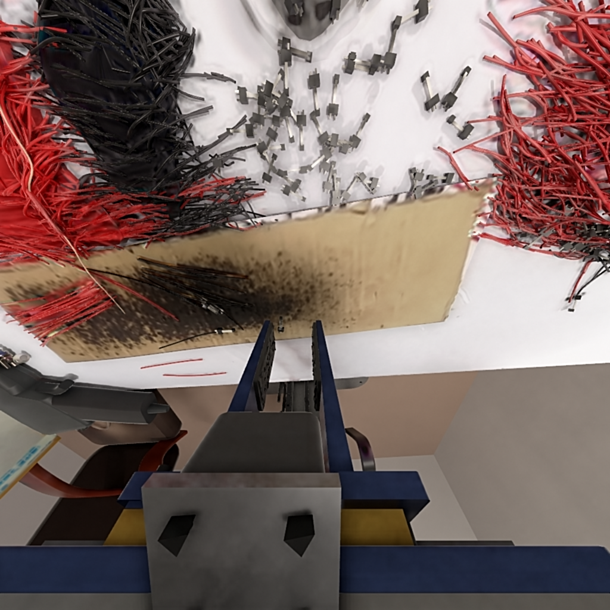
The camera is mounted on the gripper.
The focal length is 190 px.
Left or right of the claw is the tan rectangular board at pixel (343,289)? Right.
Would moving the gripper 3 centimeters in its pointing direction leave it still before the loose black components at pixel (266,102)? Yes.
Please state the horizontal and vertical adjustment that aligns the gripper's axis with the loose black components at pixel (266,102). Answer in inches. 0.5 inches to the left, 5.5 inches up.
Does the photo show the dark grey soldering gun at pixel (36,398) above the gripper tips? No.
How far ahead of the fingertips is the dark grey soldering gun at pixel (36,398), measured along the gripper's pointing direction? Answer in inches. 0.7 inches.
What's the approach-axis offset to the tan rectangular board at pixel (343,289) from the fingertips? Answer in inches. 1.6 inches.
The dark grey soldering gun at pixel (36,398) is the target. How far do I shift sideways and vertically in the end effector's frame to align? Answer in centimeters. 28.7 centimeters to the left, 10.2 centimeters down.
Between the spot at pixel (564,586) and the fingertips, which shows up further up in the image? The fingertips.
